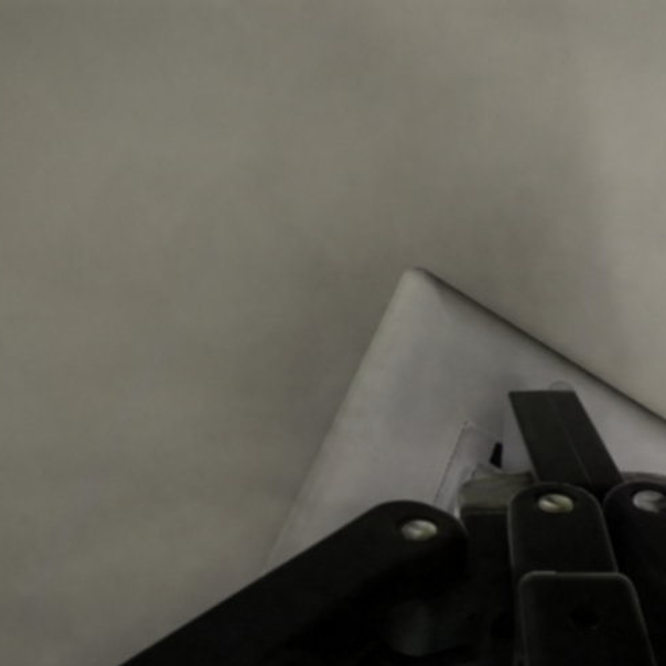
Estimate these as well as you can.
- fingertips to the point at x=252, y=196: 5.1 cm left, 3.6 cm up, 3.3 cm forward.
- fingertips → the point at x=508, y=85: 9.2 cm.
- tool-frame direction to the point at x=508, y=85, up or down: Up.
